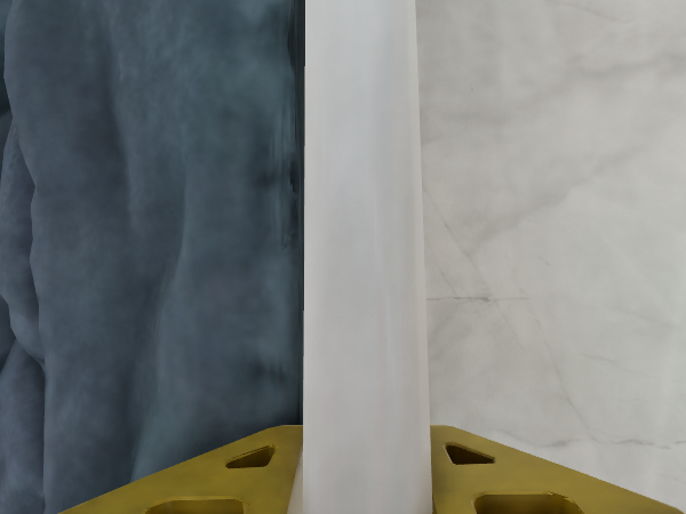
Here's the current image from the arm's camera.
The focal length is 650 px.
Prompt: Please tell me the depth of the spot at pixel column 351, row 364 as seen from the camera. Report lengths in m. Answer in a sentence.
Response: Looking through the camera, the spot at pixel column 351, row 364 is about 0.065m away.

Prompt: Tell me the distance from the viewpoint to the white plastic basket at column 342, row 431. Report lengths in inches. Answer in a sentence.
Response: Relative to the camera, the white plastic basket at column 342, row 431 sits at a depth of 2.5in.

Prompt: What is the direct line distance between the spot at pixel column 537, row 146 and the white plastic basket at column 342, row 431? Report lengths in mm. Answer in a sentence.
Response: Measured in 3D, the distance from the spot at pixel column 537, row 146 to the white plastic basket at column 342, row 431 is 173mm.

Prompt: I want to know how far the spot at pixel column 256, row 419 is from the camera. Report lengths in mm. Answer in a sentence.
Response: From the lens, the spot at pixel column 256, row 419 is about 97mm away.

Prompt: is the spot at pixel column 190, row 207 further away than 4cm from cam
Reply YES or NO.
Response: YES

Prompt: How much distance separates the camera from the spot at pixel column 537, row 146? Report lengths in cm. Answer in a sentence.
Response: The spot at pixel column 537, row 146 lies at roughly 21.5cm from the camera.

